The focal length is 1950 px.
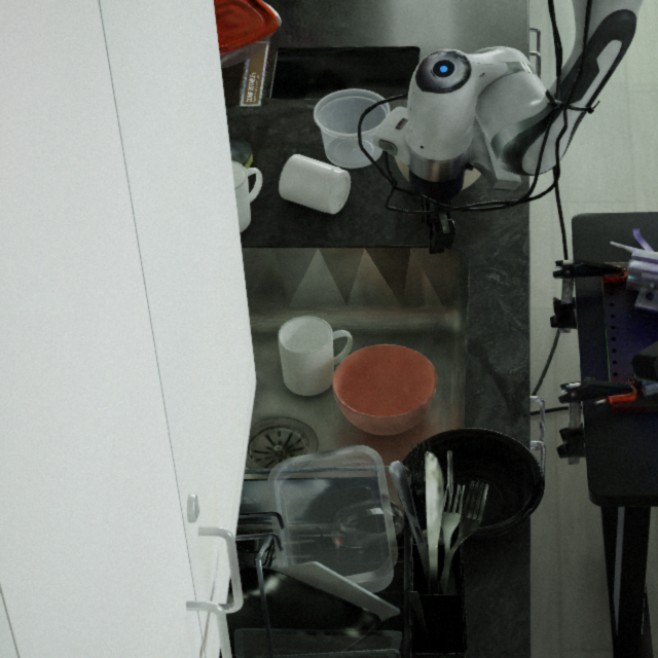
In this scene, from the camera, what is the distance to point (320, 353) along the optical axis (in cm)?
278.9

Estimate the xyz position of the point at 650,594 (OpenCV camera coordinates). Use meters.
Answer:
(0.568, 0.470, 3.448)

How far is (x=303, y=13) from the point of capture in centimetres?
331.5

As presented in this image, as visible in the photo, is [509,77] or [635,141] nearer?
[509,77]

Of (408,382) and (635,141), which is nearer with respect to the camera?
(408,382)

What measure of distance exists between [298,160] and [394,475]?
81.8 cm

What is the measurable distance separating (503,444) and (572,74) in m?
0.48

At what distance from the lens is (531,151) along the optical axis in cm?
246.2

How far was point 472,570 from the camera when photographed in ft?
7.88

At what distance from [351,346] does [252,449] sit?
0.693ft

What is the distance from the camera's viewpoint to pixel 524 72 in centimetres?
250.8

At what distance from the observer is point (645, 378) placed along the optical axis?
207.0 cm

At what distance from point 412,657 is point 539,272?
2061 millimetres

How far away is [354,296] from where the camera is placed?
2.93 meters

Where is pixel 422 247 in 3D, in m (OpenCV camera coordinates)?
(0.136, -0.120, 2.857)

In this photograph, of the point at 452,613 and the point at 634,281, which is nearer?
the point at 452,613

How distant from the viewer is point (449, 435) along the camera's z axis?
2.51 m
